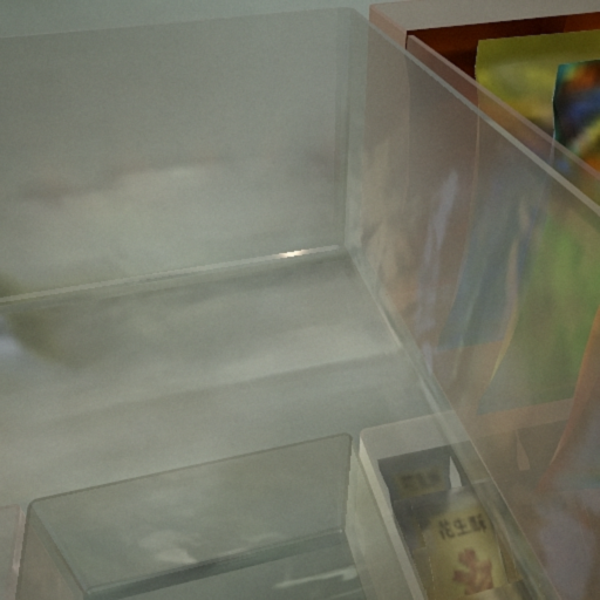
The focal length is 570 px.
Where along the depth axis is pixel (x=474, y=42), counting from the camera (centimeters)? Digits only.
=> 25.7
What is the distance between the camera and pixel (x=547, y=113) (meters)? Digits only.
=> 0.221
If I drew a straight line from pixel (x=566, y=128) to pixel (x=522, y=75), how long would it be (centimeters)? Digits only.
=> 5.5
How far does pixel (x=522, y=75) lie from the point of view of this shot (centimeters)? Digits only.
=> 21.9
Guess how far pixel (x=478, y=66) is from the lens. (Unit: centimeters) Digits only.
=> 21.5
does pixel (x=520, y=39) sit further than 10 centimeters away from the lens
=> yes
